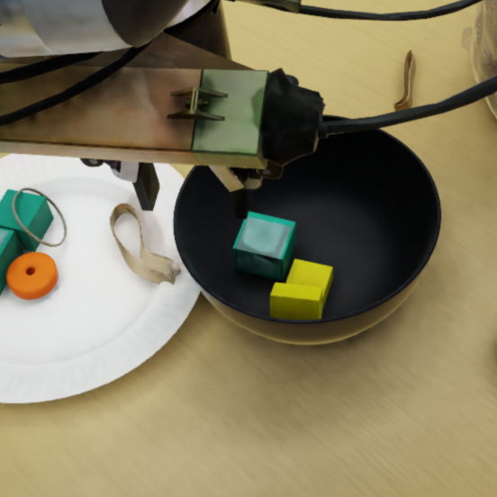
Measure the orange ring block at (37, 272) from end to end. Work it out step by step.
Real size: about 3.6 cm
Opposite edges: (9, 287), (55, 264)
Apparent size = sqrt((55 - 9)^2 + (287 - 264)^2) = 51 px
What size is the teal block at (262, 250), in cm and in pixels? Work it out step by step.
Real size: about 4.1 cm
Opposite edges: (256, 274), (271, 216)
Apparent size = sqrt((271 - 256)^2 + (274 - 216)^2) = 60 px
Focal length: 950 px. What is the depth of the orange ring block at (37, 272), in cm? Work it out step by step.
Depth = focal length * real size / apparent size = 950 * 3.6 / 51 = 67.1 cm
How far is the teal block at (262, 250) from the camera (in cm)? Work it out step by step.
Depth = focal length * real size / apparent size = 950 * 4.1 / 60 = 64.9 cm
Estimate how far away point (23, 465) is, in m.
0.59
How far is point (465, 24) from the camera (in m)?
0.80
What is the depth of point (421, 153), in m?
0.71
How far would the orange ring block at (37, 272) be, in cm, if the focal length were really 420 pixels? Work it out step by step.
Depth = focal length * real size / apparent size = 420 * 3.6 / 51 = 29.6 cm
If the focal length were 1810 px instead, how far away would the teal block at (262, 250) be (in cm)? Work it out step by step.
Depth = focal length * real size / apparent size = 1810 * 4.1 / 60 = 123.7 cm
